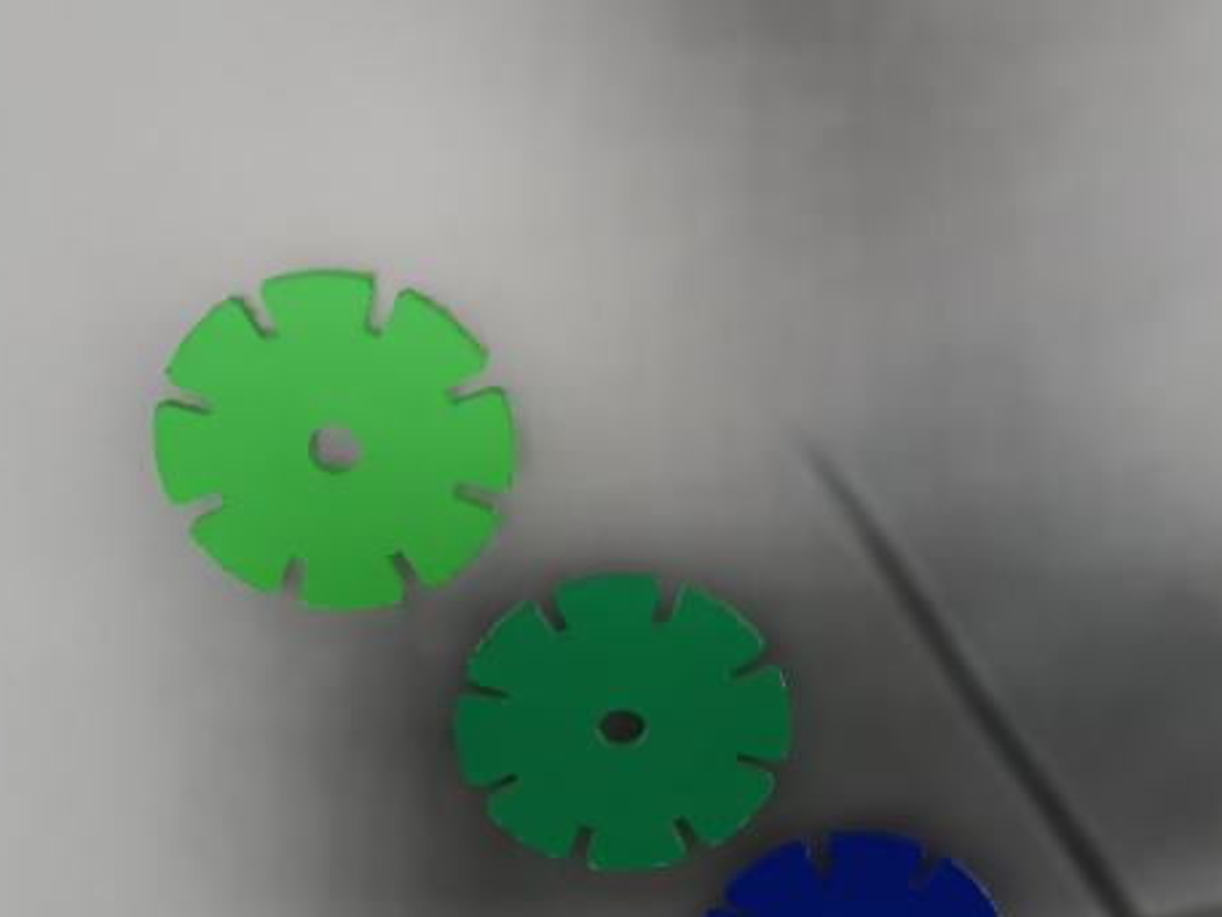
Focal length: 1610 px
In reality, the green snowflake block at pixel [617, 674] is 1.3 in wide.
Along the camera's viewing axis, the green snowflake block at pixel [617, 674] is 6.1 in out.
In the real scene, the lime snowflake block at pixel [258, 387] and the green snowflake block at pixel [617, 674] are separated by 1.7 in, point to point.
